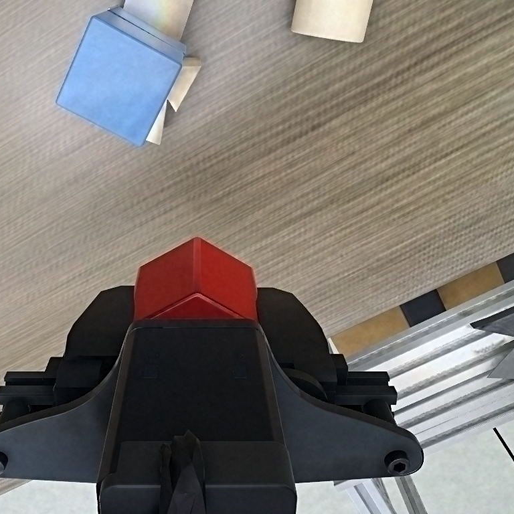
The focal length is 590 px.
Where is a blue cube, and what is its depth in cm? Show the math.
Location: (140, 75)
Endpoints: (75, 54), (165, 100)
Apparent size = sqrt((165 - 75)^2 + (100 - 54)^2) = 101 px
Real size ≈ 3.0 cm
Distance = focal length * real size / apparent size = 590 * 3.0 / 101 = 17.5 cm
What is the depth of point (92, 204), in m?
0.296
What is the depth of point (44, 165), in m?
0.288
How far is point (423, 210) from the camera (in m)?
0.299
